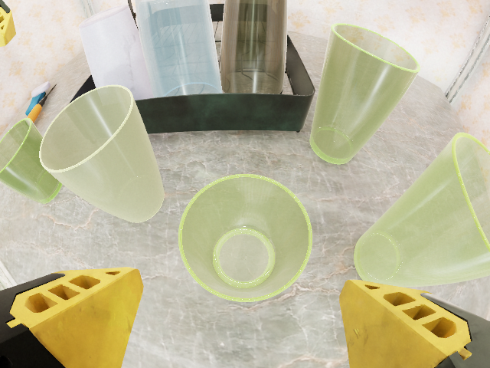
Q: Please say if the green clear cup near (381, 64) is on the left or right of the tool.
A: right
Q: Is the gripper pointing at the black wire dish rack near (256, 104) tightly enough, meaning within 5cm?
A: no
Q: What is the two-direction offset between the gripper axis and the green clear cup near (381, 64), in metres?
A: right 0.094, then up 0.114
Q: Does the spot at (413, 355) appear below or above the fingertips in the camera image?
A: below
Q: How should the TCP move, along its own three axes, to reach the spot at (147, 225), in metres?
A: left 0.097, then down 0.028, then forward 0.101
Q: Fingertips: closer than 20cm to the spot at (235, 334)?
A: yes
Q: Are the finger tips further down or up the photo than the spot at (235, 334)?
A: up
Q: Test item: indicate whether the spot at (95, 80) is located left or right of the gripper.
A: left
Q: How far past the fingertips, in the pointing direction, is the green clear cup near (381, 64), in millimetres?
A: 67
